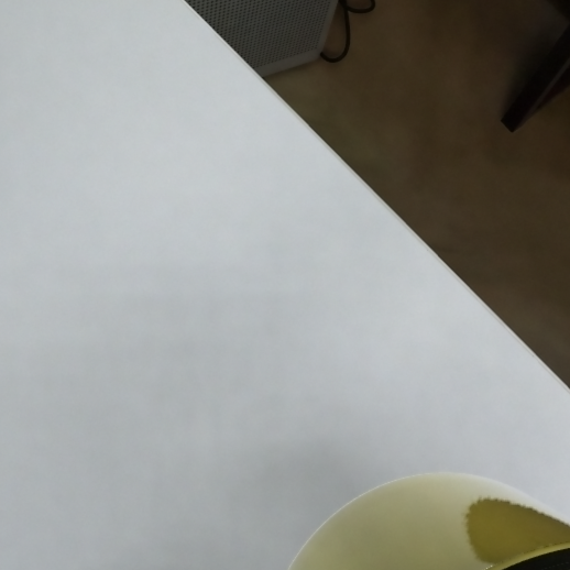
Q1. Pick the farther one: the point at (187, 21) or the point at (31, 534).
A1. The point at (187, 21)

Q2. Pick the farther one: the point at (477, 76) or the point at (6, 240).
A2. The point at (477, 76)

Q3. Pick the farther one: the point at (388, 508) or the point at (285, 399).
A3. The point at (285, 399)

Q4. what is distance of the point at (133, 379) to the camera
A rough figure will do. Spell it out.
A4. Thirty-two centimetres

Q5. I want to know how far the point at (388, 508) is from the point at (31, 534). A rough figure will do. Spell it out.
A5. Eighteen centimetres

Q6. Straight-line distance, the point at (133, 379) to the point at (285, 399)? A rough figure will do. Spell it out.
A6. Six centimetres

